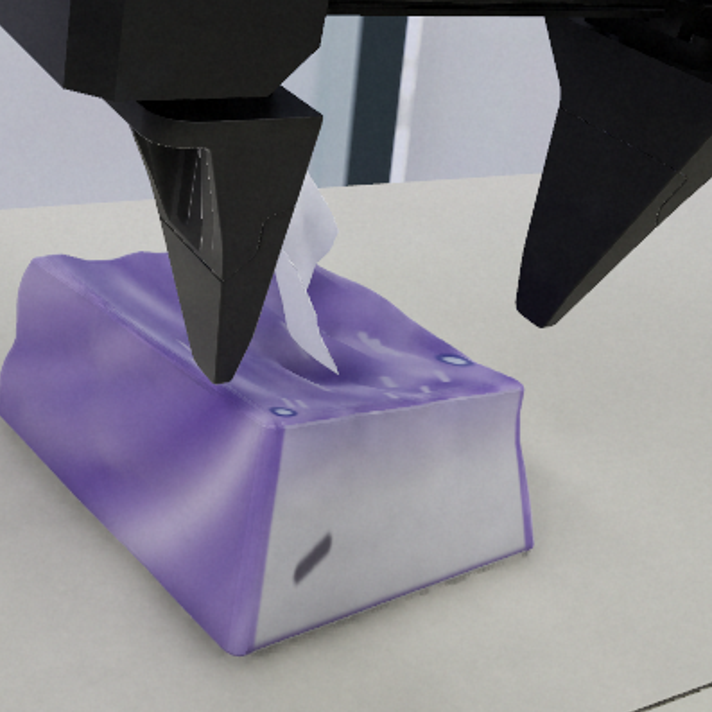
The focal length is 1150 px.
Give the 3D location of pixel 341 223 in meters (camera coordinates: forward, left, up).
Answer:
(0.567, 0.007, 0.066)

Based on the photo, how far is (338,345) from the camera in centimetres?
30.9

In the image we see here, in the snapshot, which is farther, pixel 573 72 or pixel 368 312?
pixel 368 312

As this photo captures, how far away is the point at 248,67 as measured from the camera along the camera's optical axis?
0.17 meters

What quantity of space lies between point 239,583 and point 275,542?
0.01 m

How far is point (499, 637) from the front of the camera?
27.0 centimetres

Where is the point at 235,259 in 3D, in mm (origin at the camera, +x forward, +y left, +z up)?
(201, 21, 17)

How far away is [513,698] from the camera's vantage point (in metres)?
0.25

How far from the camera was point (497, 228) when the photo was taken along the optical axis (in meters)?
0.58

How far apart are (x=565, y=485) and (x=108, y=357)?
138mm

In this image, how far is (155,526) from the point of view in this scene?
271mm

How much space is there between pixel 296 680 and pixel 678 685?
0.273 feet

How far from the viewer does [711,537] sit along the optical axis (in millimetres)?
323

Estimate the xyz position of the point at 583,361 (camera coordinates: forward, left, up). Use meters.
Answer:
(0.430, -0.083, -0.001)

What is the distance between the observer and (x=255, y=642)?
250 millimetres

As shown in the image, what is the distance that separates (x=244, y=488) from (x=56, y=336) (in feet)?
0.31

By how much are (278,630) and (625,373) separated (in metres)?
0.21

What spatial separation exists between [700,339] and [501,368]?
0.10 metres

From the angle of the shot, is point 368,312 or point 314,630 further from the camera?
point 368,312

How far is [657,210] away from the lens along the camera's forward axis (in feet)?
0.86
